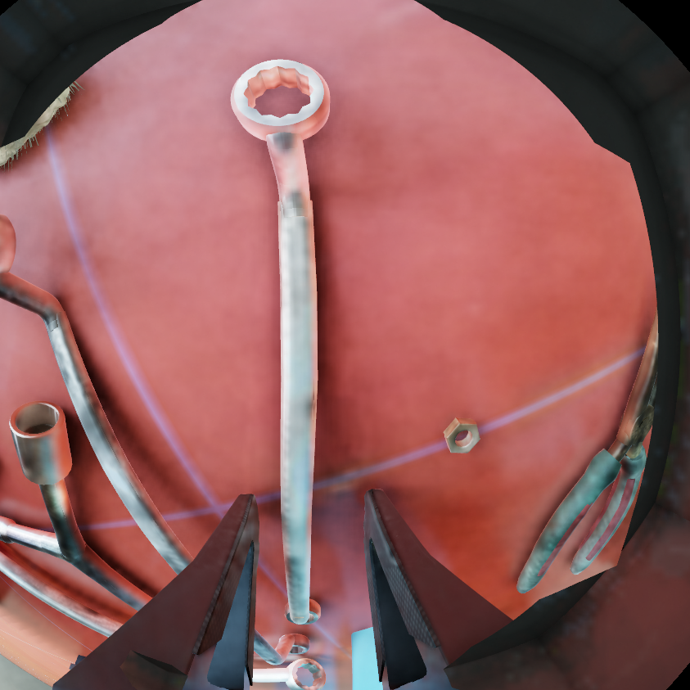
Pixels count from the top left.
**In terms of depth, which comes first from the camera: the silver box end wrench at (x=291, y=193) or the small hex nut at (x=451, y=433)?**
The silver box end wrench.

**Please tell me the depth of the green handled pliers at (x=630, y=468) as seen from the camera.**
10.2 centimetres.

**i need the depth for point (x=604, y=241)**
8.1 centimetres.

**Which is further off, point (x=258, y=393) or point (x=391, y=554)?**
Point (x=258, y=393).

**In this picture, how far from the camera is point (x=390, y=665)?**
5.8 centimetres.

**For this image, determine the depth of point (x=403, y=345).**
8.5 centimetres.

